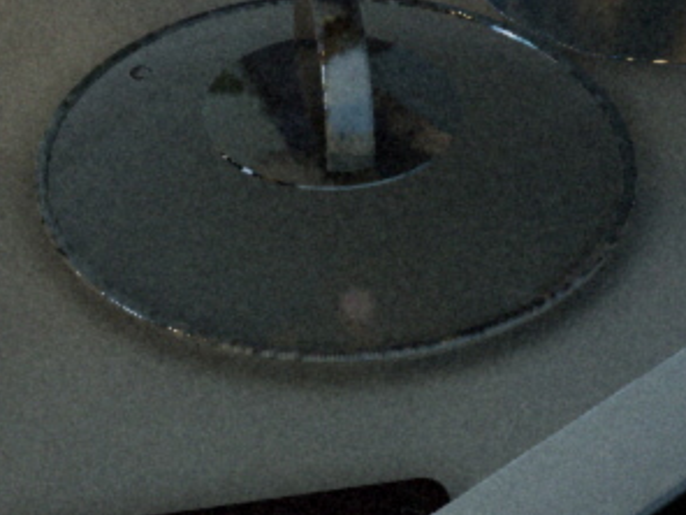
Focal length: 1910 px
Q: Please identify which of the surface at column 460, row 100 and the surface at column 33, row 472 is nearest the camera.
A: the surface at column 33, row 472
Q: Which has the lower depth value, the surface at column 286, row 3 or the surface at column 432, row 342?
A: the surface at column 432, row 342
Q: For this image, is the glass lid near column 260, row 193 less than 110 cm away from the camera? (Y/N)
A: Y
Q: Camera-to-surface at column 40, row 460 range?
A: 47.9 cm
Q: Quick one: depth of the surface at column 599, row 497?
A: 33.3 cm
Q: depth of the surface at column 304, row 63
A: 56.3 cm
